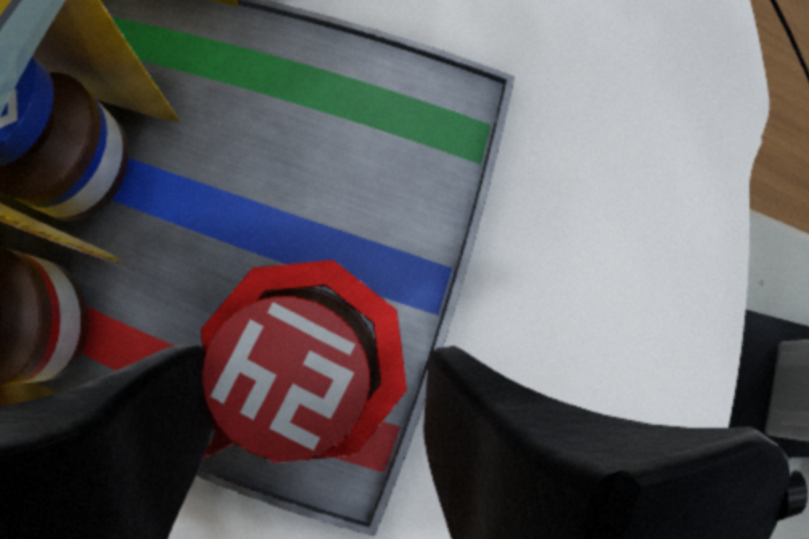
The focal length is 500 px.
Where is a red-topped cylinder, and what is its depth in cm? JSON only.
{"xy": [311, 357], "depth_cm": 9.3}
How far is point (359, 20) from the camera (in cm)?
18.4
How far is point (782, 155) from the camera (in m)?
0.98
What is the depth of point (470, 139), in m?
0.17
